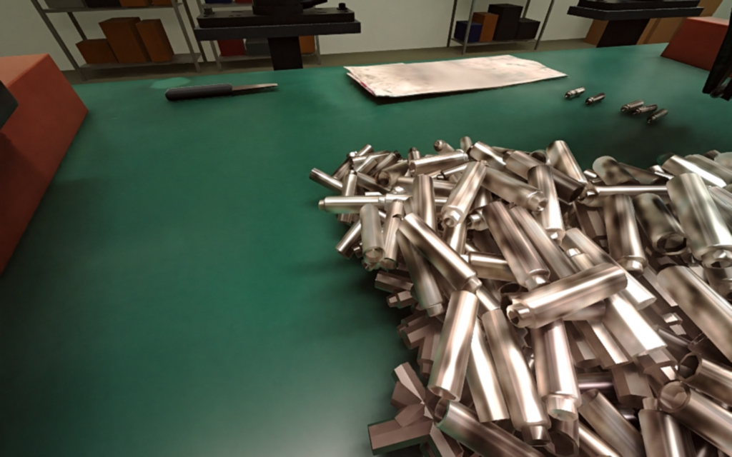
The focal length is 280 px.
how far between the spot at pixel x=51, y=365 and the flat whitish sheet located at x=418, y=73
Give it in metres. Roughly is fine. Format: JSON
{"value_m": 0.29}

Distance of the flat whitish sheet located at x=418, y=73 from the lens (metres)? Roughly is fine. Format: JSON
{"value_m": 0.26}

Which sits closer to the camera, the spot at pixel x=124, y=243 or the spot at pixel x=644, y=234, in this frame? Format: JSON
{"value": "spot at pixel x=644, y=234"}

